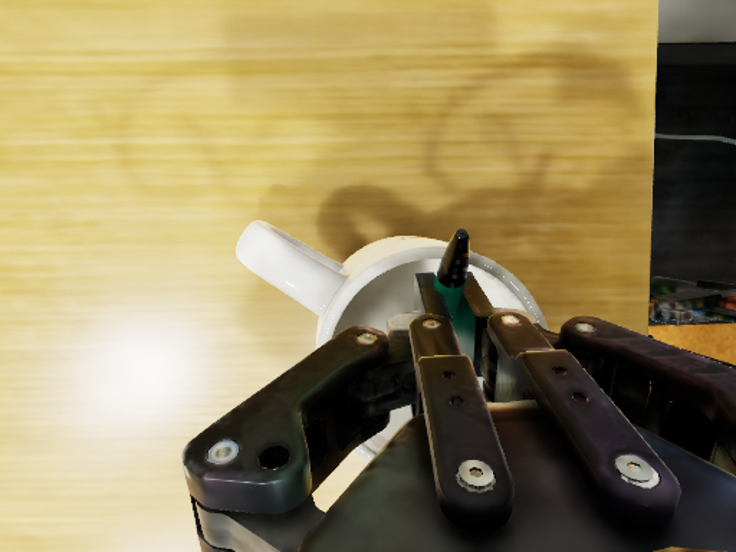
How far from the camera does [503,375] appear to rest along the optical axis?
0.383 ft

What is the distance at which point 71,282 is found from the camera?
268mm

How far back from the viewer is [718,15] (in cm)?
83.5

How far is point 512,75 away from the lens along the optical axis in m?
0.266

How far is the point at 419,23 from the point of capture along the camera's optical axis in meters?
0.262

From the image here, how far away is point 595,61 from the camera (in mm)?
267

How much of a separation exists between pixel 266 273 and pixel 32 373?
190 mm

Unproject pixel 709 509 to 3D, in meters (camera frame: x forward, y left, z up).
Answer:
(0.073, -0.054, -0.037)

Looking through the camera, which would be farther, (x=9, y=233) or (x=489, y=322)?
(x=9, y=233)

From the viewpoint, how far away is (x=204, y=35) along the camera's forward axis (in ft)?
0.852

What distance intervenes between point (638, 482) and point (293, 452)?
0.186ft

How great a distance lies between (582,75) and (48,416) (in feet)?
1.210

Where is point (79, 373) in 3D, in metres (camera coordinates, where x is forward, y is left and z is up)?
(0.272, 0.169, -0.057)

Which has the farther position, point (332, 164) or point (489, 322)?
point (332, 164)

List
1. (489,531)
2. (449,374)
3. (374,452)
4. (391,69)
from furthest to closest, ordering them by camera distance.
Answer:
(391,69)
(374,452)
(449,374)
(489,531)

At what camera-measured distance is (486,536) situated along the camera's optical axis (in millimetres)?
70

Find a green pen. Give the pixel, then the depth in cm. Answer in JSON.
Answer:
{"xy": [450, 270], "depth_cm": 14.0}

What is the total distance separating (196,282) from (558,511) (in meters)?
0.238
